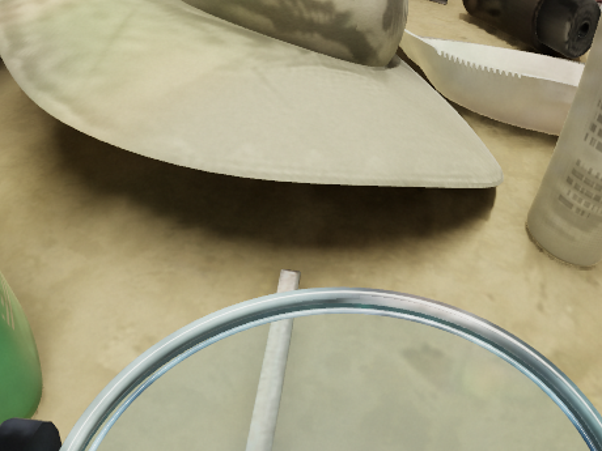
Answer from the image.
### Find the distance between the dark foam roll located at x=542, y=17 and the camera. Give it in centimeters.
I'd say 44.4 centimeters.

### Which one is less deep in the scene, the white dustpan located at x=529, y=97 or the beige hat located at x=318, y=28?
The beige hat, it seems.

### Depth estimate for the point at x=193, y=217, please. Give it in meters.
It's roughly 0.249 meters from the lens.

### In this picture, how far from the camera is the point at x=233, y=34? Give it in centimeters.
Depth: 25.5 centimeters.

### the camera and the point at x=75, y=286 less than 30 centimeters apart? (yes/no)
yes

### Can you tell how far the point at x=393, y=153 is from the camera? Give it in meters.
It's roughly 0.202 meters from the lens.

